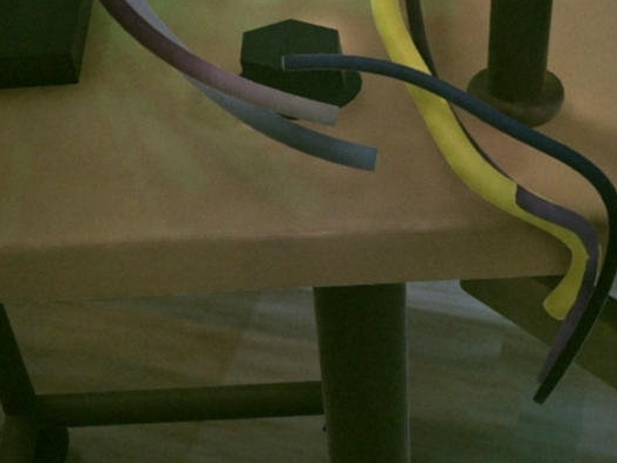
Is the gap between the camera and the spot at pixel (365, 370) smaller than 20in? True or false?
true
Which of the spot at pixel (593, 357) and the cable at (544, 213) is the camera farther from?
the spot at pixel (593, 357)
Which is more close to camera, the spot at pixel (368, 413) or the spot at pixel (320, 135)?
Closer: the spot at pixel (320, 135)
Can you tell how far the spot at pixel (457, 443) is from the camera (inches)?
Depth: 44.4in.
how far away is the spot at pixel (58, 460) from the camera in this shot
Report lengths in inches.
That's 43.8in.
how far away is the spot at pixel (170, 367) from the camera in this shot
Report lengths in inches.
Its depth is about 48.3in.
